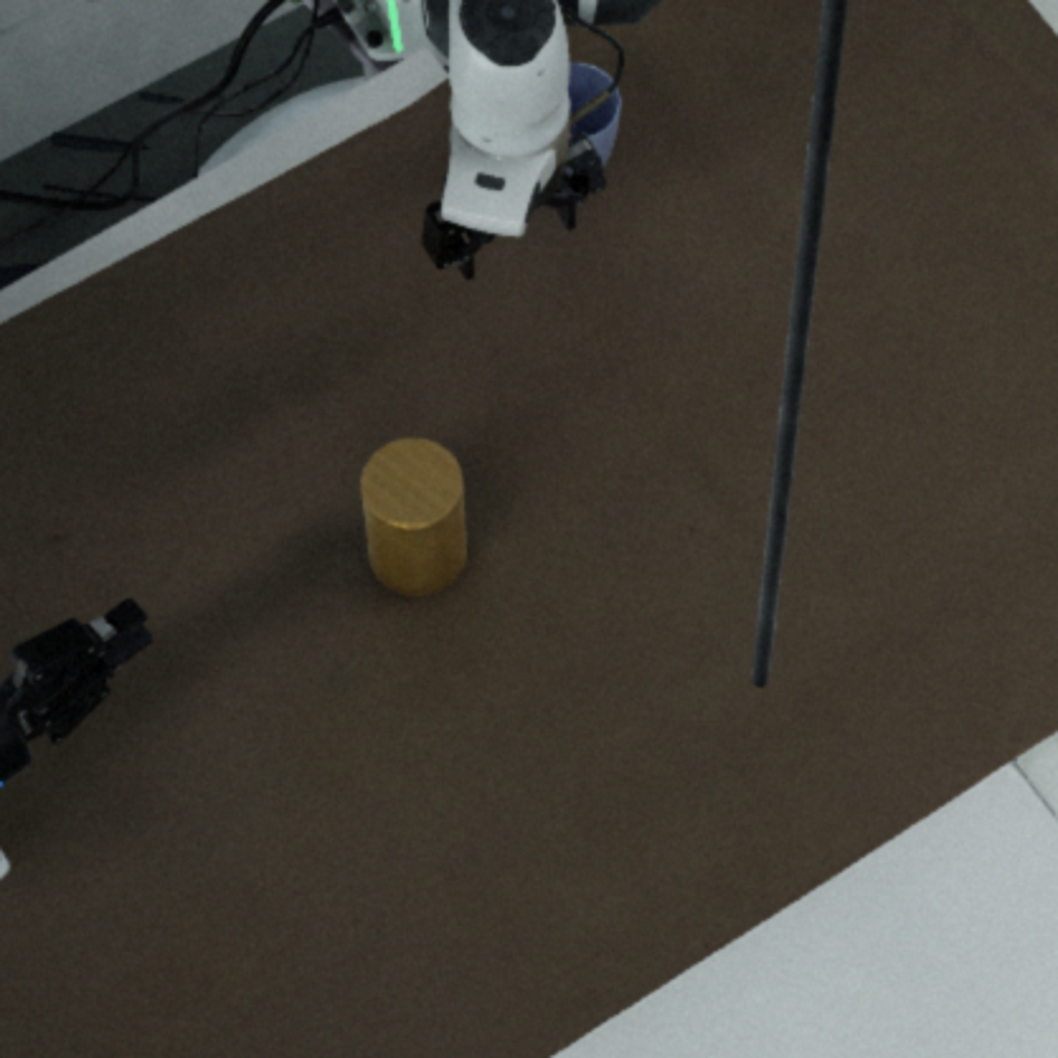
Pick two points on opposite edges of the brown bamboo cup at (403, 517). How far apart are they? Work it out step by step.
True size ≈ 7.8 cm
Endpoints: (365, 519), (464, 515)
Apparent size = √((464 - 365)² + (519 - 515)²) = 99 px
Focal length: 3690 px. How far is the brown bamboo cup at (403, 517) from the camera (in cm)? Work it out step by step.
Depth = focal length · true size / apparent size = 3690 · 7.8 / 99 = 290.7 cm
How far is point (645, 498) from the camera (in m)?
3.096
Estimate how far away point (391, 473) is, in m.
2.942
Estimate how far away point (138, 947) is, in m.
2.876
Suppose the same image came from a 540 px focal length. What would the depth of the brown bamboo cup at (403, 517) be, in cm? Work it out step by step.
Depth = focal length · true size / apparent size = 540 · 7.8 / 99 = 42.5 cm
